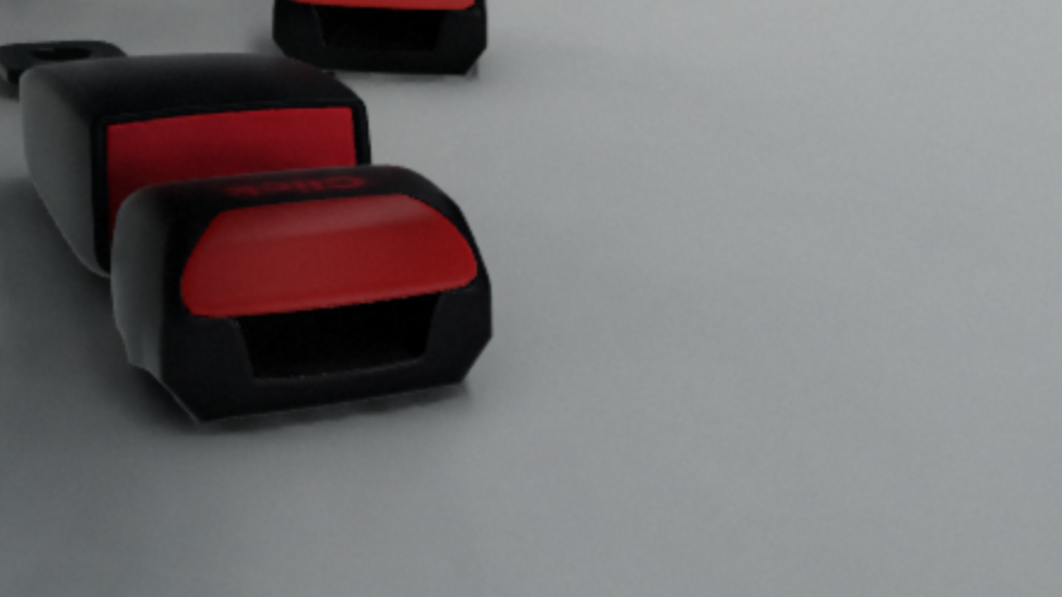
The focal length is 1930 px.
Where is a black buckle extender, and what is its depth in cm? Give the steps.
Pixel: (400, 280)
Edges: (113, 309), (486, 268)
Apparent size = √((486 - 113)² + (309 - 268)²) = 375 px
Physical size ≈ 5.7 cm
Depth = focal length × physical size / apparent size = 1930 × 5.7 / 375 = 29.3 cm
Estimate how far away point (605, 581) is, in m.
0.256
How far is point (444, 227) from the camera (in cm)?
30.0
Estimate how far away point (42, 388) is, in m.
0.297
